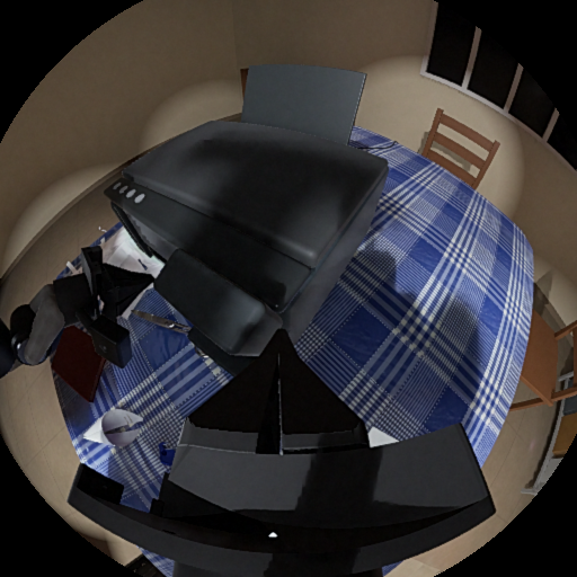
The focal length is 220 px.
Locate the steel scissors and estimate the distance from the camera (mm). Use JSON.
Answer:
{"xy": [167, 322], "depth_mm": 299}

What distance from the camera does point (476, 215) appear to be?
0.460 m

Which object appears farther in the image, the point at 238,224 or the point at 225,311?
the point at 238,224

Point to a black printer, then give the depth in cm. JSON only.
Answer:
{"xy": [299, 193], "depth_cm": 18.7}

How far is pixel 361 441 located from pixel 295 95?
1.294ft

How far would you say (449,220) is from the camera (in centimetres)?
43.6

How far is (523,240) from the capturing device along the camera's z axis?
0.430 m

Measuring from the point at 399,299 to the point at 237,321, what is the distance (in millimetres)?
297

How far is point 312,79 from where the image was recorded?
0.224 metres

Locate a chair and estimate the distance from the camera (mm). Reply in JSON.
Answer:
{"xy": [452, 147], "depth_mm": 784}

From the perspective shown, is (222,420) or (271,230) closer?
(222,420)

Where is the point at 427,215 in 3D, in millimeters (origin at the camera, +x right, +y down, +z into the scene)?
(331, -173, 438)

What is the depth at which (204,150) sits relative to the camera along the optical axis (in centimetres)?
24.7

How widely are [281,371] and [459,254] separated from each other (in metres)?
0.497

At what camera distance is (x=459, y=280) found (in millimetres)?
347

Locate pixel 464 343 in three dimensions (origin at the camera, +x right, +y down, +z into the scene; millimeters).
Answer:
(296, 92, 283)

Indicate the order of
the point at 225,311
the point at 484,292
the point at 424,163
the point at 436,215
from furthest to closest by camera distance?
1. the point at 424,163
2. the point at 436,215
3. the point at 484,292
4. the point at 225,311

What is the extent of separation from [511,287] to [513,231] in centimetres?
30.4

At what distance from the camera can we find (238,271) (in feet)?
0.508

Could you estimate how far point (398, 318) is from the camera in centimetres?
31.0

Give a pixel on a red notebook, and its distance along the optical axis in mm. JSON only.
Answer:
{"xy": [68, 364], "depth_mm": 243}
